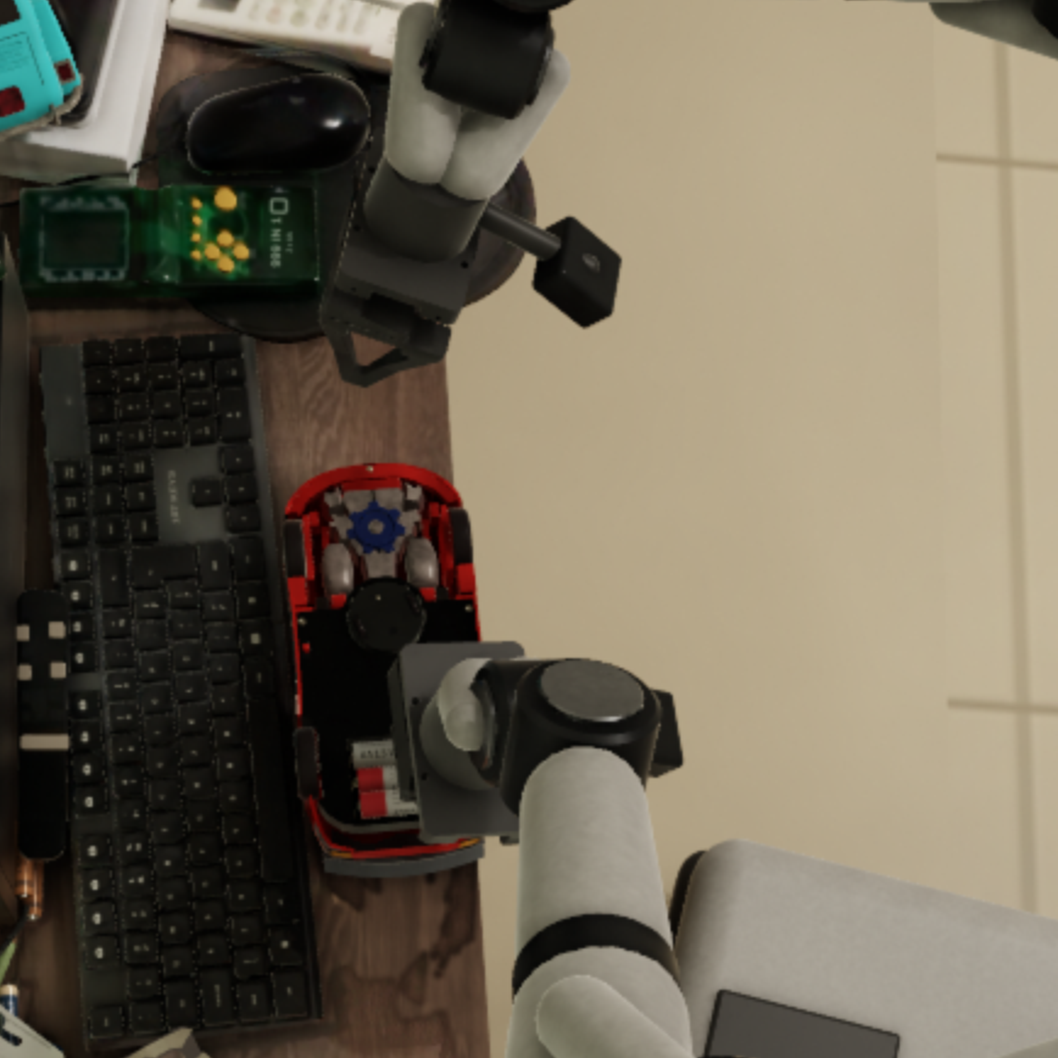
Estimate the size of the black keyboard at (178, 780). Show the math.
Actual size ≈ 42.1 cm
Edges: (134, 336), (204, 1035)
Size in pixels = √((204 − 134)² + (1035 − 336)²) = 702 px
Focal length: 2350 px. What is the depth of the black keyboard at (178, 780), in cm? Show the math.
Distance = focal length × actual size ÷ size in pixels = 2350 × 42.1 ÷ 702 = 140.9 cm
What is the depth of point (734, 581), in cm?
222.1
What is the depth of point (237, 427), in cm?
139.4
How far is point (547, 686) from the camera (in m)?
1.006
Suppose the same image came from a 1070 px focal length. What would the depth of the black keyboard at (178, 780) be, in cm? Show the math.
Distance = focal length × actual size ÷ size in pixels = 1070 × 42.1 ÷ 702 = 64.2 cm
